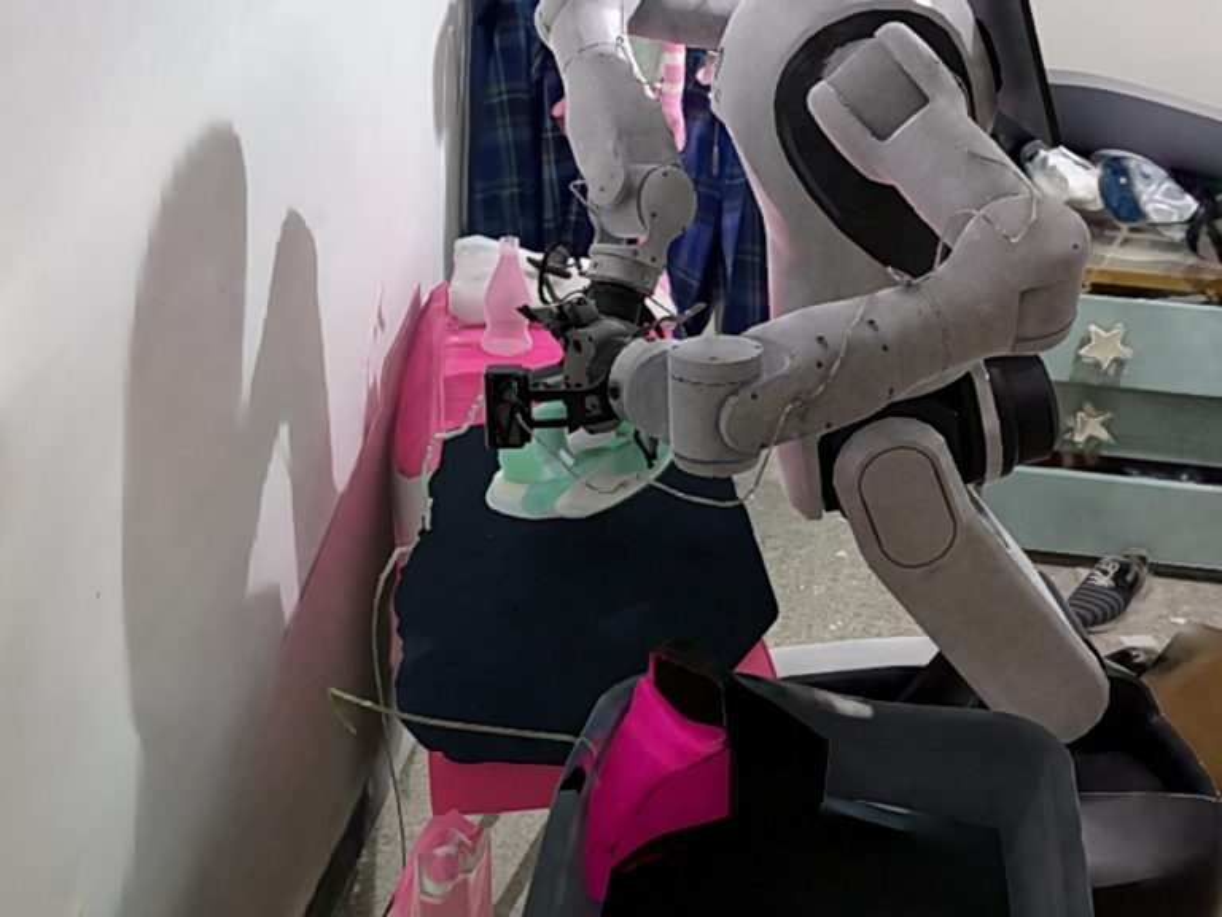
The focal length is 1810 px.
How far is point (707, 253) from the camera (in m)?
2.884
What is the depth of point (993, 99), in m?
1.943
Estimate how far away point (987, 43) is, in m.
1.951
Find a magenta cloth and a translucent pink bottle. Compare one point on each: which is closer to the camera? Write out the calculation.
Magenta cloth: pixel (646, 784), depth ~ 128.8 cm
Translucent pink bottle: pixel (503, 284), depth ~ 239.0 cm
Comparison: 128.8 < 239.0
Closer to the camera: magenta cloth
